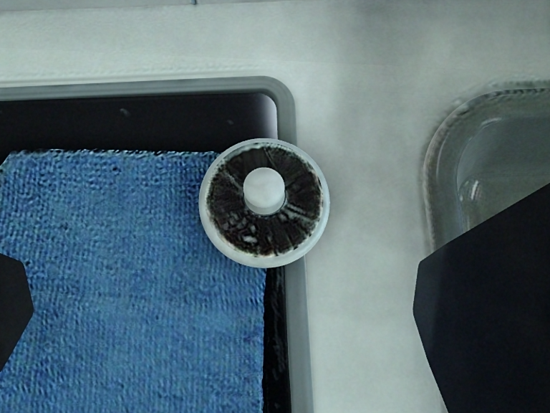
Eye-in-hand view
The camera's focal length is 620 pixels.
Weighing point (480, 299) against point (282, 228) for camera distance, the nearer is point (480, 299).
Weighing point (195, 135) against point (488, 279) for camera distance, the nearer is point (488, 279).
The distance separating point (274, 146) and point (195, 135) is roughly 5 centimeters.
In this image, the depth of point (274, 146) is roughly 22 centimeters.
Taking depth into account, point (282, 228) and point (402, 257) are 6 centimeters apart.
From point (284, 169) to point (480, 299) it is 14 centimeters.
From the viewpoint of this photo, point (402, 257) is 24 centimeters away.
